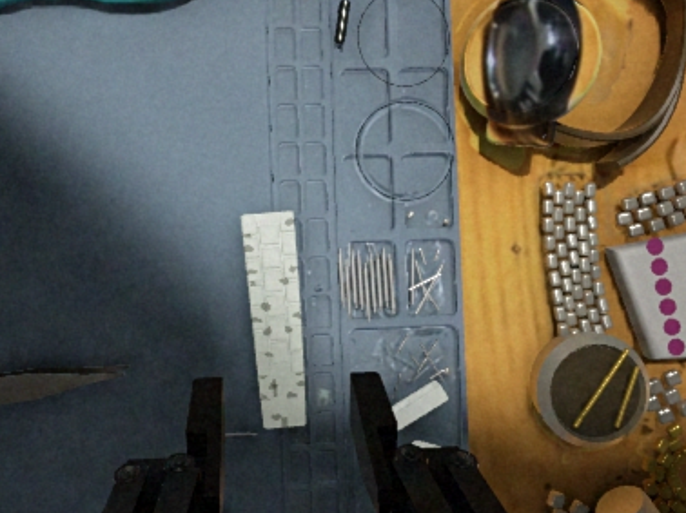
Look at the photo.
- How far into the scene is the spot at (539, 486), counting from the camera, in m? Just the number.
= 0.265
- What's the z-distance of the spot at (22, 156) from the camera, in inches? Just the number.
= 8.8
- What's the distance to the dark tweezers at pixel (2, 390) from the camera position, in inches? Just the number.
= 8.8
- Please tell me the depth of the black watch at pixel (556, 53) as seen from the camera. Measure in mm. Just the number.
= 216
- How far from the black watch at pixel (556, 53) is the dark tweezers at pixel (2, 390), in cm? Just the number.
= 20.4
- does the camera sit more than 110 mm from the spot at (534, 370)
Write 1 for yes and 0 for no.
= 1
